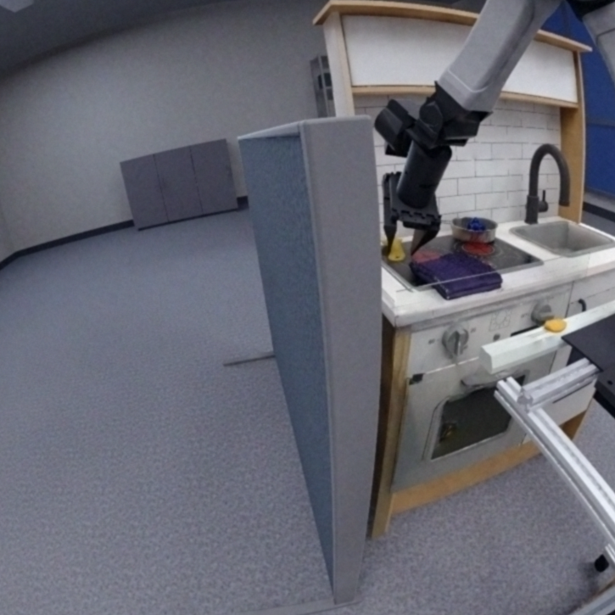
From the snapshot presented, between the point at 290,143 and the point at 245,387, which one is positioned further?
the point at 245,387

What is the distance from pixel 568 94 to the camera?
57.4cm

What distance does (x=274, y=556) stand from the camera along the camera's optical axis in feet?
2.399

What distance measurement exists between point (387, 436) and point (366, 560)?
408mm

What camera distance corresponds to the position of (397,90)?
517 millimetres

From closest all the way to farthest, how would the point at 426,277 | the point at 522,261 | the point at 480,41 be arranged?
the point at 480,41 → the point at 426,277 → the point at 522,261

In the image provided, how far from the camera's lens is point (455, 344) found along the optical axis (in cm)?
48.3

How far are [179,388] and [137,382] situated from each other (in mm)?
211

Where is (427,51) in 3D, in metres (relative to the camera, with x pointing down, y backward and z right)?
(-0.437, -0.493, 0.224)

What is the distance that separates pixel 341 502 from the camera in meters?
0.371

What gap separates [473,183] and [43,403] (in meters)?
1.768

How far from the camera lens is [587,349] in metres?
0.319

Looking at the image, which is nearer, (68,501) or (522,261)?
(522,261)

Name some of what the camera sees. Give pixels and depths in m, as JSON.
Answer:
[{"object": "silver metal pan", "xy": [462, 233], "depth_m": 0.634}]

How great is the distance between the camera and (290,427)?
1127mm

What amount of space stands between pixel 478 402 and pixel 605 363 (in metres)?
0.311

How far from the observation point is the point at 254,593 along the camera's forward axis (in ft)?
2.100

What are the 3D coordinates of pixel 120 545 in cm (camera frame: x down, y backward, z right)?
(65.2, -73.0, -47.8)
